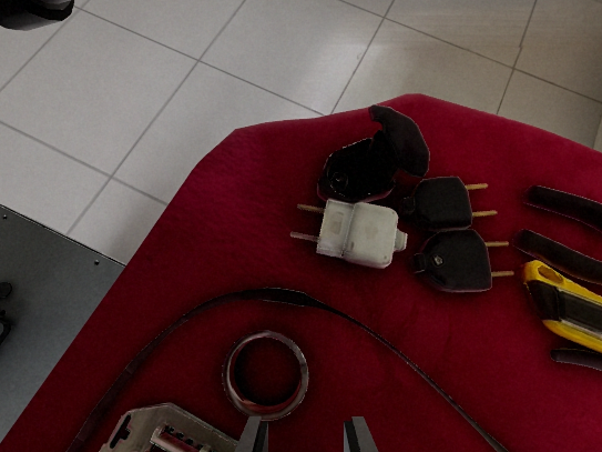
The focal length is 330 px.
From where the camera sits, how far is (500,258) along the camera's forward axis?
8.27 inches

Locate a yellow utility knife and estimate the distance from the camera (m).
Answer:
[590, 331], 0.178 m

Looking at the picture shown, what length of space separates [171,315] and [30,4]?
153 millimetres

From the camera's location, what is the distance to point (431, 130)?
23.8 cm

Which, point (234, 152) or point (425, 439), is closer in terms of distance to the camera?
point (425, 439)

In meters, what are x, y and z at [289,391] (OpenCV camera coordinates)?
(-0.006, 0.091, 0.184)

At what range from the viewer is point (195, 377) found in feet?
0.607

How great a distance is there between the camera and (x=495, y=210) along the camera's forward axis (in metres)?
0.211

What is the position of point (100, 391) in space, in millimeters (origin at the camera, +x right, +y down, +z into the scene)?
(-109, 89, 182)

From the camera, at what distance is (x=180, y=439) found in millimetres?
173

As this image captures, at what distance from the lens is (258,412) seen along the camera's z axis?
0.165 m

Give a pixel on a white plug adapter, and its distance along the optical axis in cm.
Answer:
[342,233], 19.8 cm

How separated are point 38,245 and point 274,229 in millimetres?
631

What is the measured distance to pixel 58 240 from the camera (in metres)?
0.631

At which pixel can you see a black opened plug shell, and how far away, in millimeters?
[369, 173], 219 millimeters

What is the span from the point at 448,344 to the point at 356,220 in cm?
9.0

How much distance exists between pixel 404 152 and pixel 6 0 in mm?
173

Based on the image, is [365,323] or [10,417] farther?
[10,417]

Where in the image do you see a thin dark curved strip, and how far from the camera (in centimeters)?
(266, 295), 19.3 centimeters

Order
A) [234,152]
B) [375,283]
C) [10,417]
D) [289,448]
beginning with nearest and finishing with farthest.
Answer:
[289,448], [375,283], [234,152], [10,417]

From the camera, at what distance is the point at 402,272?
0.675 feet
